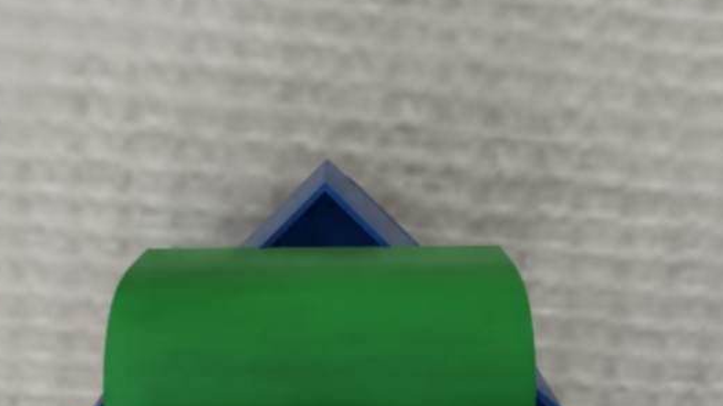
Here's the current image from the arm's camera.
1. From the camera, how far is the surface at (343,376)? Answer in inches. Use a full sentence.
The estimated depth of the surface at (343,376) from the camera is 6.1in.
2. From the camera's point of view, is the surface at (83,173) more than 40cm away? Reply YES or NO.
NO.
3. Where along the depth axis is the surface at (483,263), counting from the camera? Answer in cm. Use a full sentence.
From where the picture was taken, the surface at (483,263) is about 17.3cm away.
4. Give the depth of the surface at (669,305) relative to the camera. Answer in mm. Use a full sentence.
The estimated depth of the surface at (669,305) from the camera is 251mm.
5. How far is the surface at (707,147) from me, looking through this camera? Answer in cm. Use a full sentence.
Along the camera's viewing axis, the surface at (707,147) is 24.5cm out.
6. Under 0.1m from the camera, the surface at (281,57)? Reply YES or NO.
NO.
